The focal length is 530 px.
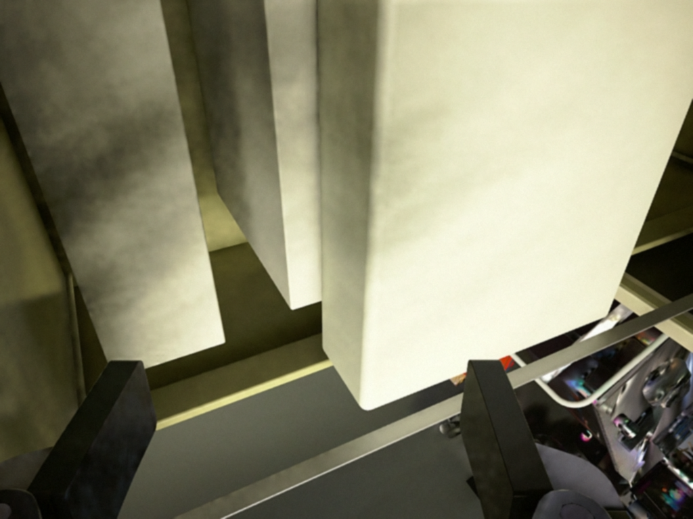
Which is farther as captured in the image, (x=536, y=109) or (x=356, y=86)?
(x=536, y=109)

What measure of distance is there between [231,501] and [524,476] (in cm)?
21.4

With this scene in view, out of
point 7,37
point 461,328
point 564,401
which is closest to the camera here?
point 7,37

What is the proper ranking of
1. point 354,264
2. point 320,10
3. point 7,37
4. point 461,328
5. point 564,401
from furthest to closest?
point 564,401 → point 461,328 → point 354,264 → point 320,10 → point 7,37

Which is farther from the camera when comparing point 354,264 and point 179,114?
point 354,264

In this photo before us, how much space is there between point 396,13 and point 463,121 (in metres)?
0.057

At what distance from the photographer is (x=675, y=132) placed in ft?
0.962

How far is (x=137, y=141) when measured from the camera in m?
0.224

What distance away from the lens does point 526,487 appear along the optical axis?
3.50 inches

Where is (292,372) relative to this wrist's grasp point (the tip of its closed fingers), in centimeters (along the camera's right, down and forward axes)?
(-2.6, 4.7, 20.9)

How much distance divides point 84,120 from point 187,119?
0.639 feet

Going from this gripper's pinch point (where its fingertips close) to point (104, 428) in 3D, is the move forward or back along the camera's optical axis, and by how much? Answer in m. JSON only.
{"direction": "back", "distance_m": 0.032}

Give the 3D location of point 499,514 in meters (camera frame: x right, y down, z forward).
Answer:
(0.028, 0.047, 0.097)

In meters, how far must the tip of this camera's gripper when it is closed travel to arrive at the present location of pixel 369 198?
0.107

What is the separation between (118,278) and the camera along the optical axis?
0.253m

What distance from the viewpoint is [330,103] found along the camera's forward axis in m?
0.238

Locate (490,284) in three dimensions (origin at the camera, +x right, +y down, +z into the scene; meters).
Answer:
(0.080, 0.014, 0.290)

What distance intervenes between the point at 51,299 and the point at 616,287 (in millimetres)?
371

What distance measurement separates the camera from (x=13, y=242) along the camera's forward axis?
0.887 ft

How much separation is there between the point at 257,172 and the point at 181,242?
0.069 m

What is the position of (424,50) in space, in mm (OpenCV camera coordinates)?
(29, -78, 195)

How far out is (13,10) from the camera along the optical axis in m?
0.182

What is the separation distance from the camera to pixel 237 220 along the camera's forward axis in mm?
393

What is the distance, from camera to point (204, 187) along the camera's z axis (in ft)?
1.421

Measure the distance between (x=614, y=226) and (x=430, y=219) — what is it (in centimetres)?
14.3

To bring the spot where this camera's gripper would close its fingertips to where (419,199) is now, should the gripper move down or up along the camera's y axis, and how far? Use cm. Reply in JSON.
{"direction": "up", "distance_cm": 5.4}

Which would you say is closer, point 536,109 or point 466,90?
point 466,90
